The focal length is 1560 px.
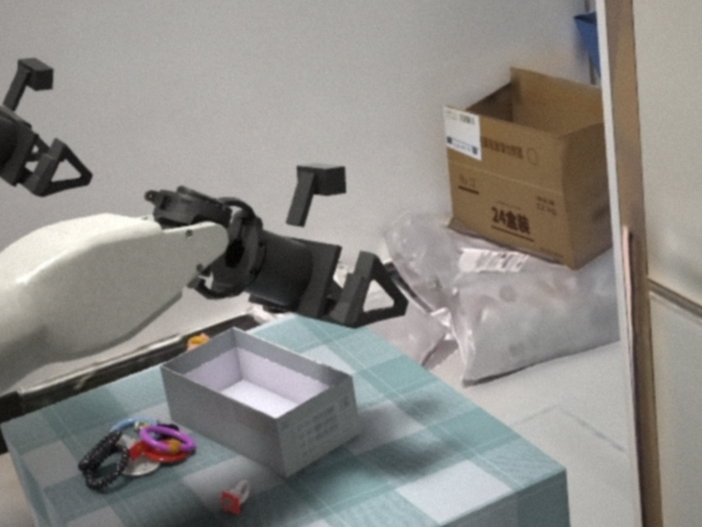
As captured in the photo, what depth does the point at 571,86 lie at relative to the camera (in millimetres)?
2581

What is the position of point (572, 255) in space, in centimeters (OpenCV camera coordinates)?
(34.9, -1.2, 246.4)

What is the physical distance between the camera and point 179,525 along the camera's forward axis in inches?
56.62

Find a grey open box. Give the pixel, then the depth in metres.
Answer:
[221, 403], 1.522 metres

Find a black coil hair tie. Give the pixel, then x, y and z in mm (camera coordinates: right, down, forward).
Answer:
(87, 461), at (-256, 193, 1521)

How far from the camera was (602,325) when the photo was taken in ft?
8.161

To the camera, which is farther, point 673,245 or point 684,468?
point 684,468

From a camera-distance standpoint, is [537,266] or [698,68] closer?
[698,68]

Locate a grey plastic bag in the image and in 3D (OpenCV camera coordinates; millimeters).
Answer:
(552, 314), at (316, 79, 2454)

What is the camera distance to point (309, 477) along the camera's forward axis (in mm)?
1482

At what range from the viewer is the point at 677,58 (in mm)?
1048

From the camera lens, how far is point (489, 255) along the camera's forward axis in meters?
2.560

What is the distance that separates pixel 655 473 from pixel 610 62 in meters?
0.341

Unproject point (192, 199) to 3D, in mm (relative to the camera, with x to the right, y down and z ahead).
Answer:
(-130, -53, 1283)

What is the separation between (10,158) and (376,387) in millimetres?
504

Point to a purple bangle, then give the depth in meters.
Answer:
[166,432], 1.570 meters

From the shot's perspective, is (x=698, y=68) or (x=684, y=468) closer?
(x=698, y=68)

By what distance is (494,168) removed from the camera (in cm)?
253.3

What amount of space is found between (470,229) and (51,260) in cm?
152.6

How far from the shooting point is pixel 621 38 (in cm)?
109.4

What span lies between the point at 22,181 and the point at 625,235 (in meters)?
0.842
